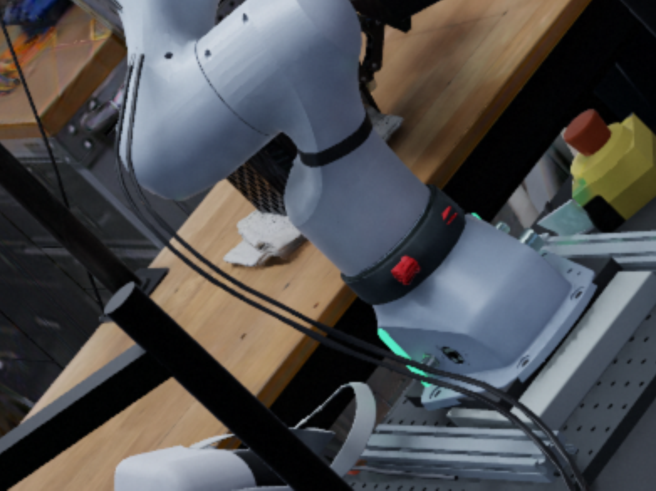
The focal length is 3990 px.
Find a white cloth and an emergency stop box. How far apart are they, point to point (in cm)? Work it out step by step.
White cloth: pixel (257, 240), depth ≈ 424.2 cm
Emergency stop box: pixel (611, 196), depth ≈ 374.5 cm
Difference in the image plane ≈ 36.7 cm
Depth difference = 424.2 - 374.5 = 49.7 cm
Distance = sqrt(difference in the image plane^2 + depth difference^2) = sqrt(36.7^2 + 49.7^2) = 61.8 cm
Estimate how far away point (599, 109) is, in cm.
475.7
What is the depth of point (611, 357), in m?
3.495
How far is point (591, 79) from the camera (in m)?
4.193
